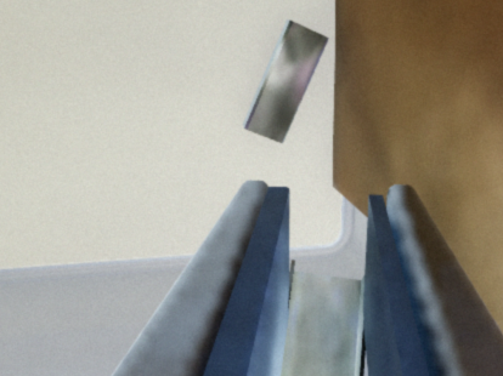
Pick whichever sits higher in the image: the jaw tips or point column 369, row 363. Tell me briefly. In the image, the jaw tips appear higher than point column 369, row 363.
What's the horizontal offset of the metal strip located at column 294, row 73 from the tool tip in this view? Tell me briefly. Close to 0.4 inches left.
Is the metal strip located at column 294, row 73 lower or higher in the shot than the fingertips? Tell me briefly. In the shot, the metal strip located at column 294, row 73 appears higher than the fingertips.
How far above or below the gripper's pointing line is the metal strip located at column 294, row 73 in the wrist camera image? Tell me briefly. Around 0.6 inches up, I think.
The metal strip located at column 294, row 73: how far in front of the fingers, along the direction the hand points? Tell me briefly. Roughly 3.2 inches.
